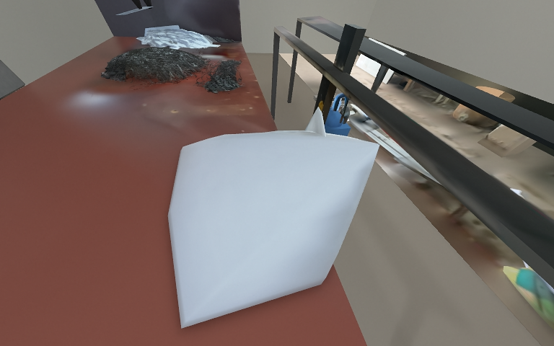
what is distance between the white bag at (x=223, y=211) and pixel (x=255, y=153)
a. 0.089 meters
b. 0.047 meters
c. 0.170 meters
a.

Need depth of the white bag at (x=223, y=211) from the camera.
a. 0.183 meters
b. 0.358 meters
a.

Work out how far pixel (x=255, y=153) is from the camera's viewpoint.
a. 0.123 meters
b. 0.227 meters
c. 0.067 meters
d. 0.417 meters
b.

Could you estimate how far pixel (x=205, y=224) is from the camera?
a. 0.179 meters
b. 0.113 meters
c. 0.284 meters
a.

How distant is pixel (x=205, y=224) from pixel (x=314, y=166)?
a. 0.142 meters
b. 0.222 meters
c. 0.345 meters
a.

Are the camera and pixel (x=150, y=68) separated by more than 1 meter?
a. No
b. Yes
a.

